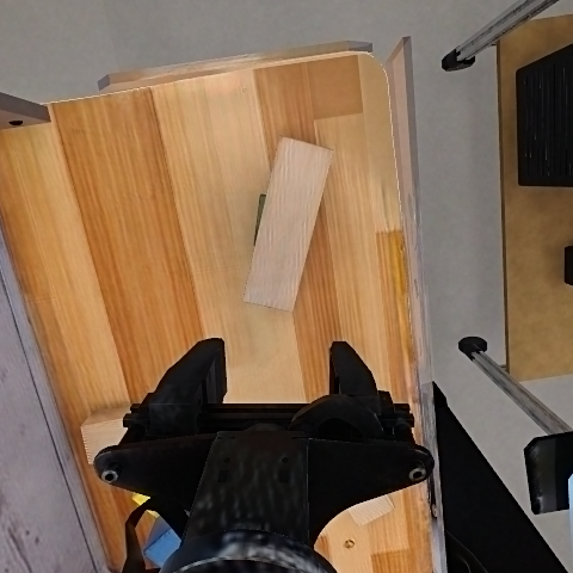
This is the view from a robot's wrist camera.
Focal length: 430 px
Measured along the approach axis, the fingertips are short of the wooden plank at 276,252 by 5 centimeters.
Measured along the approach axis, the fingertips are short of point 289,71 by 11 centimeters.
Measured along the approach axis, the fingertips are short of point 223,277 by 10 centimeters.
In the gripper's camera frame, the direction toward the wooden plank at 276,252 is up.
